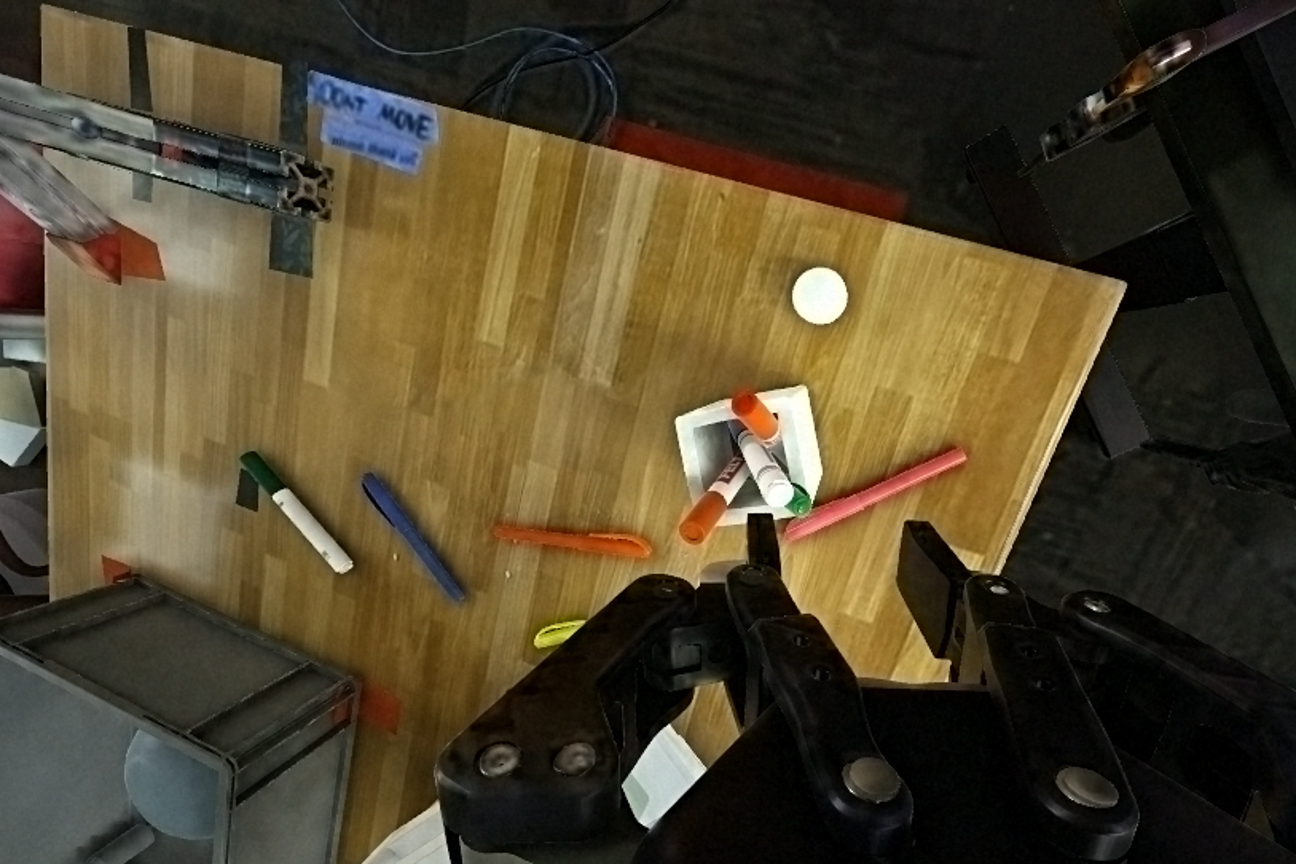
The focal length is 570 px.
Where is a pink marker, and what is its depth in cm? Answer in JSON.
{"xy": [939, 461], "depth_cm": 38.0}
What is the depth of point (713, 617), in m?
0.118
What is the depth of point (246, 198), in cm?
42.5
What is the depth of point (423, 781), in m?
0.556
